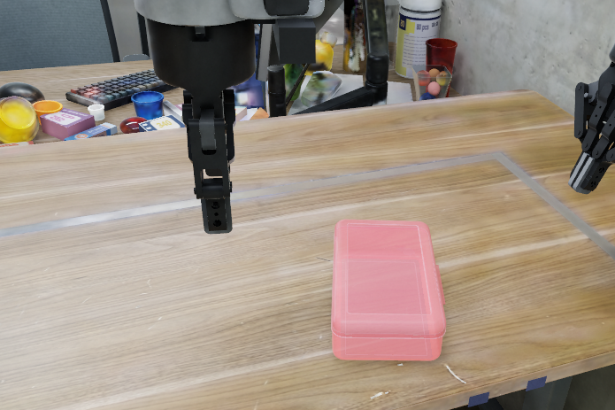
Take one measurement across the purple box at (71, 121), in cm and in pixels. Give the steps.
Actual size ≈ 11.2 cm
Edges: (42, 131), (92, 115)
Size in the image = √((92 - 42)² + (131 - 115)²) = 52 px
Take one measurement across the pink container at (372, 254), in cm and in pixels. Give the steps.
Actual size ≈ 12.4 cm
Edges: (332, 290), (443, 290)
Size in the image = 443 - 332 = 111 px
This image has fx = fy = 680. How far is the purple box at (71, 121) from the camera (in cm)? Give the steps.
Distance = focal length × actual size / size in the image = 680 × 11.2 / 52 = 146.5 cm
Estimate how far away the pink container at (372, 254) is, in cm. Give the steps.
Distance = focal length × actual size / size in the image = 680 × 12.4 / 111 = 76.0 cm
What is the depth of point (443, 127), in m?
1.244
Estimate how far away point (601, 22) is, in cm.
121.2
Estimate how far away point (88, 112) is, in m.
1.549
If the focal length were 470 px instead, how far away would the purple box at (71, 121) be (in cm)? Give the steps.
Distance = focal length × actual size / size in the image = 470 × 11.2 / 52 = 101.2 cm
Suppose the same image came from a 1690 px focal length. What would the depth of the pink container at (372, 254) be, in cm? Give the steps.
Distance = focal length × actual size / size in the image = 1690 × 12.4 / 111 = 188.8 cm
